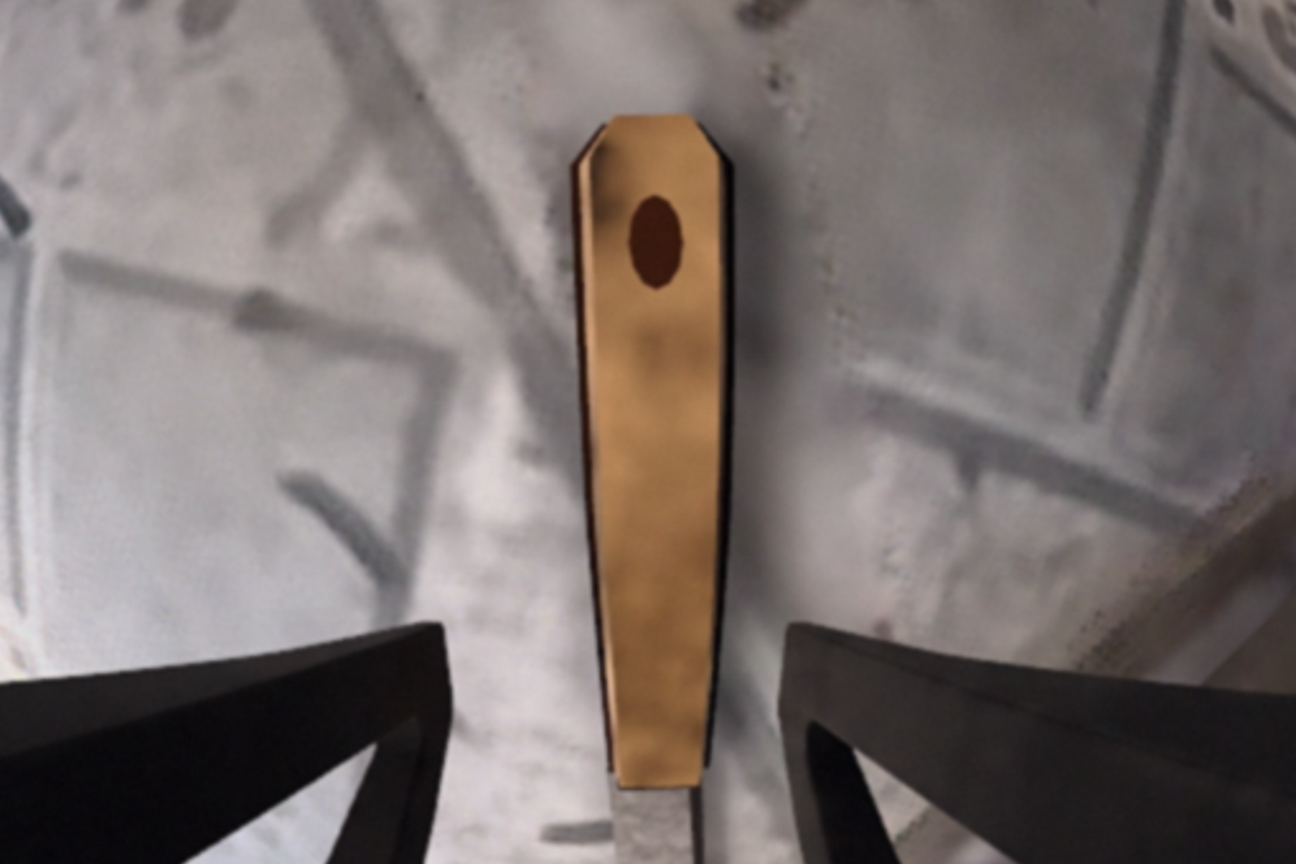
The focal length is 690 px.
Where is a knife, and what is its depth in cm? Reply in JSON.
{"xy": [664, 265], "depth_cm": 8.3}
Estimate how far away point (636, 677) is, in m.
0.100
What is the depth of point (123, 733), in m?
0.028
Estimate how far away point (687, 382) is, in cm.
8.7
